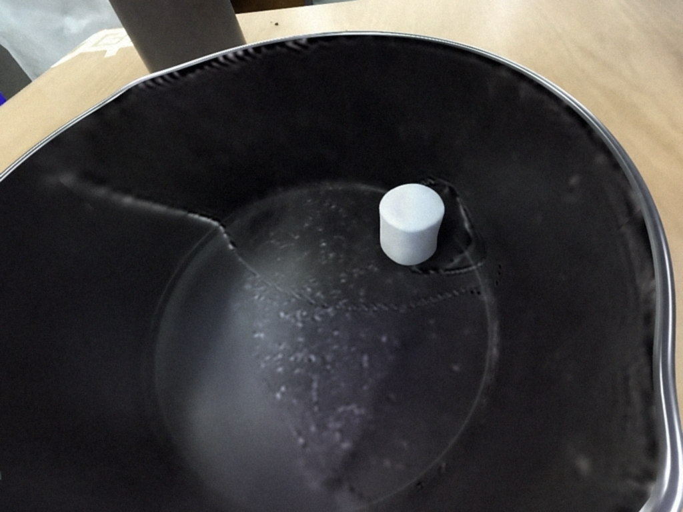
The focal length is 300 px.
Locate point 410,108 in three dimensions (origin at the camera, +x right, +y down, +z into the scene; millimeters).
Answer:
(29, -62, 124)

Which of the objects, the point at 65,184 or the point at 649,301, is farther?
the point at 65,184

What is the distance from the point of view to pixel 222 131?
0.459ft

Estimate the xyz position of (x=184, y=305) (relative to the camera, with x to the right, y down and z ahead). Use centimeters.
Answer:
(-7.6, 2.4, 14.4)

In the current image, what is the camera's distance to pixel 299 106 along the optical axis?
14.0 centimetres

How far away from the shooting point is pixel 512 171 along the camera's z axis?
0.325ft

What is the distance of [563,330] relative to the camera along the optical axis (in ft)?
0.232

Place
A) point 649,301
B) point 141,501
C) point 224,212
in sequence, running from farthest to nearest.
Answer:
point 224,212 > point 141,501 > point 649,301

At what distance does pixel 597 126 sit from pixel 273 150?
133 millimetres

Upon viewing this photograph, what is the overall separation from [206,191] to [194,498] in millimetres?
128

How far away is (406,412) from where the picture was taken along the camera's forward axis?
10.7cm

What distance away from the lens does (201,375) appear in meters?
0.123

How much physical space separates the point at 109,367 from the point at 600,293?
0.152 metres

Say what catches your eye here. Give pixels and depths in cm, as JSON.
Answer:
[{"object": "small white cylinder", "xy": [406, 237], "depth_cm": 12.1}]

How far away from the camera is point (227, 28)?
24.9 centimetres

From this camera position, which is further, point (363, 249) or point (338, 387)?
point (363, 249)

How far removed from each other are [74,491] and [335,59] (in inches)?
6.21

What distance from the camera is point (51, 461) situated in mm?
72
